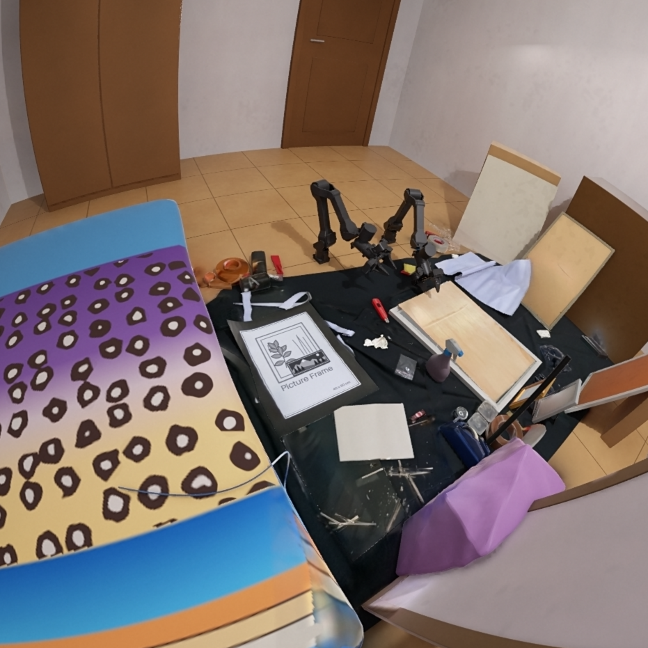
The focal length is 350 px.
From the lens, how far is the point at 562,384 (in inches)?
51.91

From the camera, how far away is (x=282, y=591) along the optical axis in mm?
565

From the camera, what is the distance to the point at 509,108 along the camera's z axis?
6.473 feet

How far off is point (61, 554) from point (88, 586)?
0.329 ft

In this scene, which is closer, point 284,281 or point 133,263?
point 133,263

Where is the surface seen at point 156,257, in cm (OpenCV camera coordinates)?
(-65.9, -26.1, 124.6)

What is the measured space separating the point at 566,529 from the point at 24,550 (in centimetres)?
114.2

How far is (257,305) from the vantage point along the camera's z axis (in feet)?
4.646

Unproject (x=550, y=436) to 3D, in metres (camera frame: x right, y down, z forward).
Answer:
(0.891, 0.449, 1.125)

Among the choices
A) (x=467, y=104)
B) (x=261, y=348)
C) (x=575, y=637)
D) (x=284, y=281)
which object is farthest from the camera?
(x=467, y=104)

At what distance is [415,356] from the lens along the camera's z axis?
1328 mm

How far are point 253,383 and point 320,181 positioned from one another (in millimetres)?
895

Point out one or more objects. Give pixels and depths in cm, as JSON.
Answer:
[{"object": "pale wooden board", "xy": [480, 348], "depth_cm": 137.6}, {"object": "purple plastic bag", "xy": [480, 521], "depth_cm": 60.6}]

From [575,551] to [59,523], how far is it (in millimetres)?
1025

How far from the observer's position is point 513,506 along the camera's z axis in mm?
611

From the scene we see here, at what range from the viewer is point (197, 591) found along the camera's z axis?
533mm

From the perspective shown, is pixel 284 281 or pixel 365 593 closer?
pixel 365 593

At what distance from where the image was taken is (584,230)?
1418 millimetres
